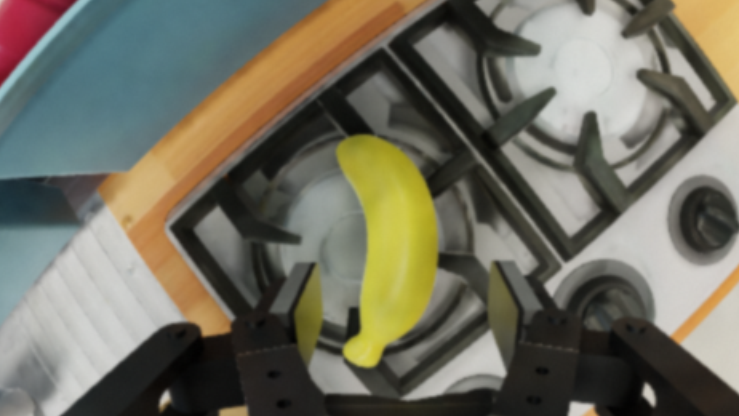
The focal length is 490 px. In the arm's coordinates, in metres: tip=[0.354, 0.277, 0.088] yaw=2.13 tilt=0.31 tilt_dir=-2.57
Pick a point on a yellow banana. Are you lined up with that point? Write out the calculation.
Yellow banana: at (397, 301)
Going straight down, the gripper lands at: (404, 283)
Error right in the image: about -0.003 m
Error up in the image: about -0.007 m
Image right, in the arm's axes = (cos(yaw), sin(yaw)) = (cos(2.13), sin(2.13)) = (-0.531, 0.848)
Image up, in the arm's axes = (-sin(yaw), cos(yaw)) = (-0.848, -0.531)
Move = error right * image right + error up * image up = -0.003 * (-0.531, 0.848) + (-0.007) * (-0.848, -0.531) = (0.008, 0.001) m
Target = tip + move = (0.354, 0.277) + (0.008, 0.001) = (0.362, 0.278) m
Distance to move = sqrt(0.008^2 + 0.001^2) = 0.008 m
Lined up (within 0.02 m)? 0.008 < 0.02, so yes
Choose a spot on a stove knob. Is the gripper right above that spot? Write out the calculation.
Stove knob: at (699, 216)
Going straight down, the gripper lands at: (404, 283)
Error right in the image: about 0.149 m
Error up in the image: about 0.026 m
Image right, in the arm's axes = (cos(yaw), sin(yaw)) = (cos(2.13), sin(2.13)) = (-0.531, 0.848)
Image up, in the arm's axes = (-sin(yaw), cos(yaw)) = (-0.848, -0.531)
Move = error right * image right + error up * image up = 0.149 * (-0.531, 0.848) + 0.026 * (-0.848, -0.531) = (-0.101, 0.113) m
Target = tip + move = (0.354, 0.277) + (-0.101, 0.113) = (0.253, 0.390) m
Distance to move = sqrt((-0.101)^2 + 0.113^2) = 0.152 m
Lined up (within 0.02 m)? 0.152 >= 0.02, so no
